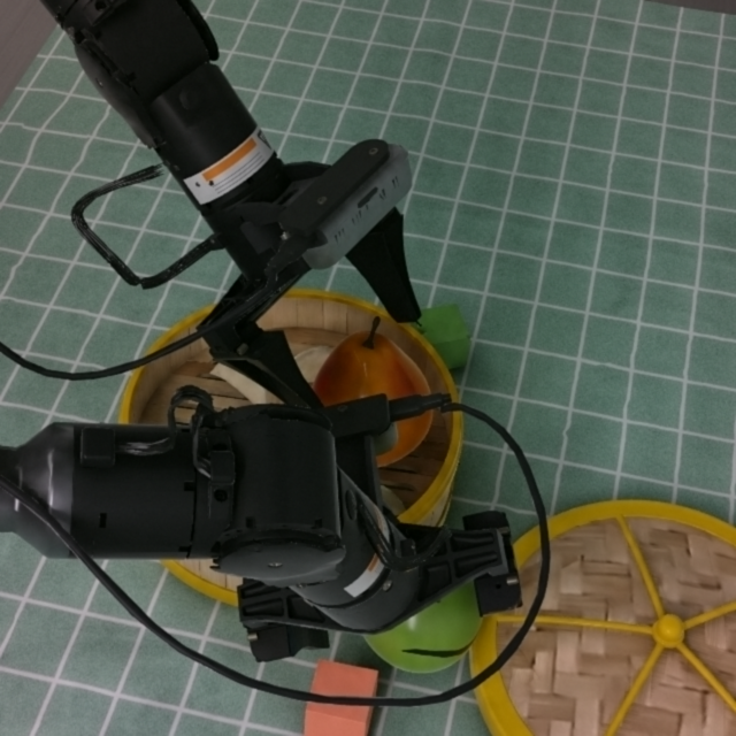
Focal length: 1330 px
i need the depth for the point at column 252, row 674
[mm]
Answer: 794 mm
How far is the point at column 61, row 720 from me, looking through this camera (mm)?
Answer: 774 mm
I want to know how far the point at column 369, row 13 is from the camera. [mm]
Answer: 1234 mm
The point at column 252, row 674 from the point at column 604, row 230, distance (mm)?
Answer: 468 mm
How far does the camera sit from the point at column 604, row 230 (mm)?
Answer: 1054 mm
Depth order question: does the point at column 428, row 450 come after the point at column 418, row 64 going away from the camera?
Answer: No
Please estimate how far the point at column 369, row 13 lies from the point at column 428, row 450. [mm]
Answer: 527 mm
